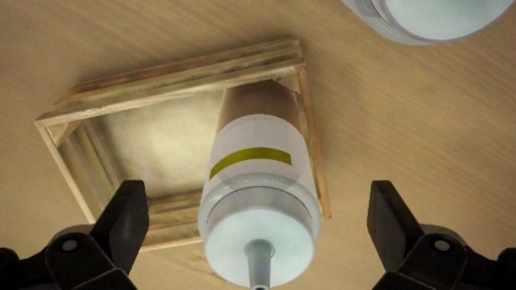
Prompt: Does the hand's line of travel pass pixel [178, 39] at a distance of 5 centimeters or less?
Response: no

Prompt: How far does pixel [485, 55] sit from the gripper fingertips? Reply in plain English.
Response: Something like 20.2 centimeters.

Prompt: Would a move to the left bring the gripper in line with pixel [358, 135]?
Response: no

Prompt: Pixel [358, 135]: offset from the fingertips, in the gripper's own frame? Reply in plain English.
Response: Move the gripper 7.6 centimeters right, 3.0 centimeters down and 13.3 centimeters forward.

